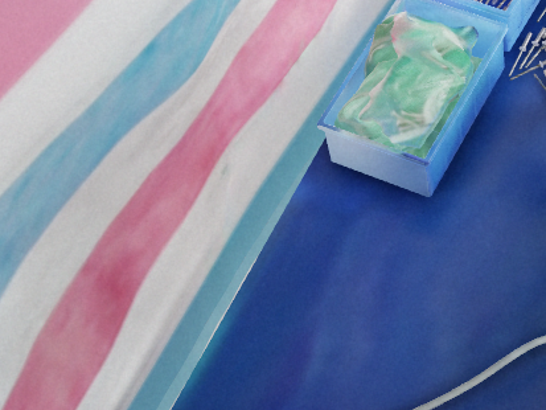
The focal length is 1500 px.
### Quick one: depth of the green packet @ (459, 68)? Reply in plain English.
The range from the camera to the green packet @ (459, 68) is 114.4 centimetres.

### how about point (405, 109), is it farther than 200 centimetres from the camera
no

### From the camera, how far is point (286, 117)? Reply in plain English.
The camera's distance to point (286, 117) comes out to 123.2 centimetres.

### What depth would a depth sensor at the camera report for point (156, 381)? Reply in plain English.
The depth at point (156, 381) is 117.8 centimetres.

